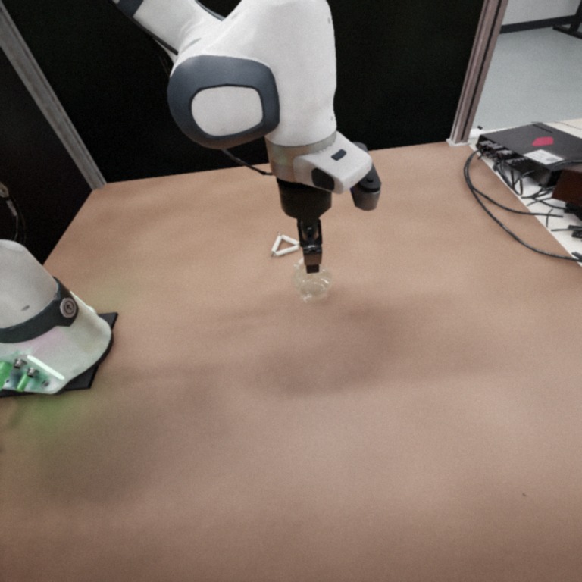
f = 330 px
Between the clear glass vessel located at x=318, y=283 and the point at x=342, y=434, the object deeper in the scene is the clear glass vessel located at x=318, y=283.
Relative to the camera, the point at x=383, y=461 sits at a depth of 45.4 cm.
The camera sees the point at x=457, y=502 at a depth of 41.5 cm.
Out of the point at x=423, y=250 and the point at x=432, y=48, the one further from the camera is the point at x=432, y=48.
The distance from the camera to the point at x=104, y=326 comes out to 63.4 cm.
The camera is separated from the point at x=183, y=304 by 69.1 cm.
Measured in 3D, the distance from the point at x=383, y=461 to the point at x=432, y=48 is 104.9 cm.
